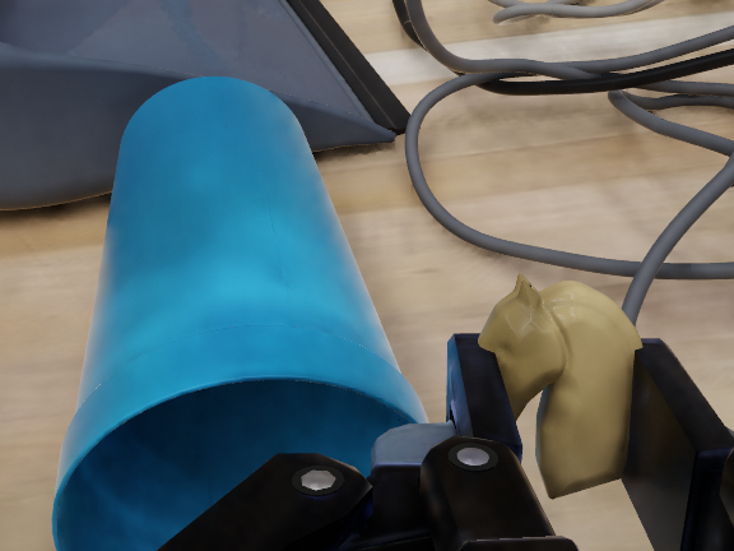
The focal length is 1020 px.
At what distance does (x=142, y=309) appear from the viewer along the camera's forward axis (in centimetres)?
22.8

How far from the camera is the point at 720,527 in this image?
0.124 metres

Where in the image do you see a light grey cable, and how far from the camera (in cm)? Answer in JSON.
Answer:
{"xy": [633, 7], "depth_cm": 39.5}

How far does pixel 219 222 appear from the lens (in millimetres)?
248

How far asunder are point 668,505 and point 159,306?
125mm

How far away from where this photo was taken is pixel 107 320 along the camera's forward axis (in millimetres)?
237

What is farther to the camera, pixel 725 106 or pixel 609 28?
pixel 609 28

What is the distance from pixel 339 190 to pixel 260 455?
0.121 meters

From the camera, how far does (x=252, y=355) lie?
20.3 cm

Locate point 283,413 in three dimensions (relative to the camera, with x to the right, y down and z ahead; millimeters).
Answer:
(-24, 40, 298)

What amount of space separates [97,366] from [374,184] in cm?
17.2

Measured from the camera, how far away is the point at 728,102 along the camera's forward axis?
394 mm

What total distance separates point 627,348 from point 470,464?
4.8 cm

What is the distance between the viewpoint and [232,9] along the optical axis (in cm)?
45.6

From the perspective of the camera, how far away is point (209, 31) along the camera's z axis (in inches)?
17.27

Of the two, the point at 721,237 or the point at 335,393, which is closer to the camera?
the point at 335,393

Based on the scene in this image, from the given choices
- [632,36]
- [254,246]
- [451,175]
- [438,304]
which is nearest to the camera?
[254,246]

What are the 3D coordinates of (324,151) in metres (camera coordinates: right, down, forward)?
(-0.016, -0.048, 0.393)
